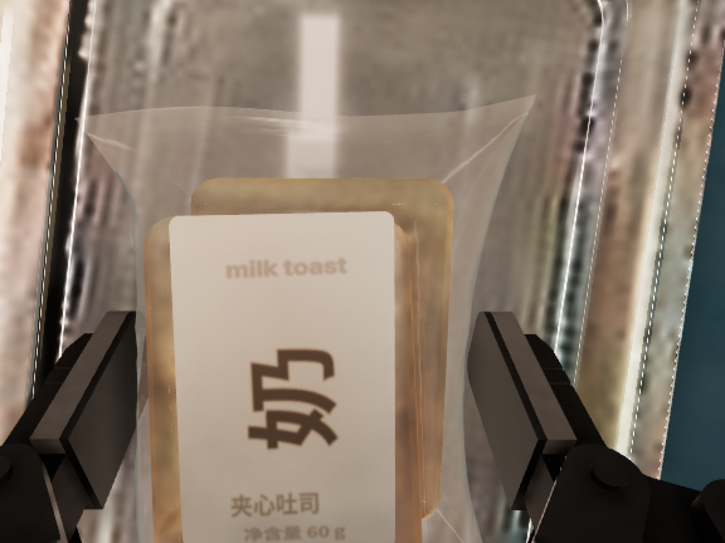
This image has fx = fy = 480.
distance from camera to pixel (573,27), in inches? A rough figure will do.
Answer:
approx. 6 inches
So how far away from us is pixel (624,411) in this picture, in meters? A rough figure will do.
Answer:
approx. 0.13 meters
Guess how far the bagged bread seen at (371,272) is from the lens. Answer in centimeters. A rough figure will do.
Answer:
approx. 10 centimeters
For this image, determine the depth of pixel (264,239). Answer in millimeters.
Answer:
approx. 98 millimeters
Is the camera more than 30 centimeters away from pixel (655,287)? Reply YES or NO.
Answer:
NO
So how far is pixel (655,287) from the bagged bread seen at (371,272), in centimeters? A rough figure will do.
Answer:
approx. 8 centimeters
